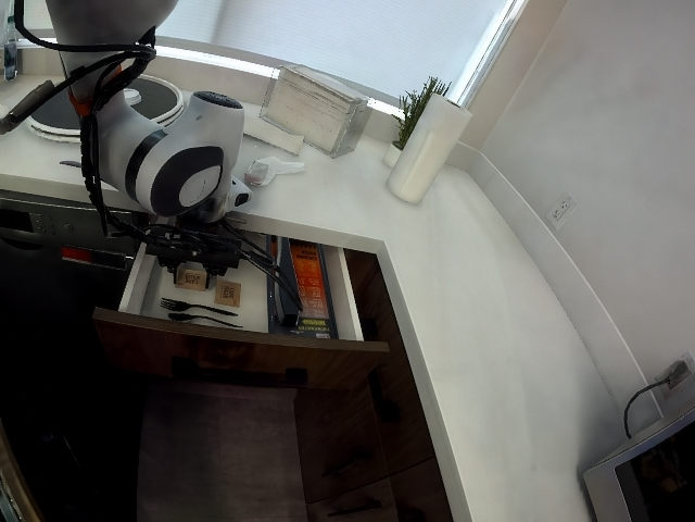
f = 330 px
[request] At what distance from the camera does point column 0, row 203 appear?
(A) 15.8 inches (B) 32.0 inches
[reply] A
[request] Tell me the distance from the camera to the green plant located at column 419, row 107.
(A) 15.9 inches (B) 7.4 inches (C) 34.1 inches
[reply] C
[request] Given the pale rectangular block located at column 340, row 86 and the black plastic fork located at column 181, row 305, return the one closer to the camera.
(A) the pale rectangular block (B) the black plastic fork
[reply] B
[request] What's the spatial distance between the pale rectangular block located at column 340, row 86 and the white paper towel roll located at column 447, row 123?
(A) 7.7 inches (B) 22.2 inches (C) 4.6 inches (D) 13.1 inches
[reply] D
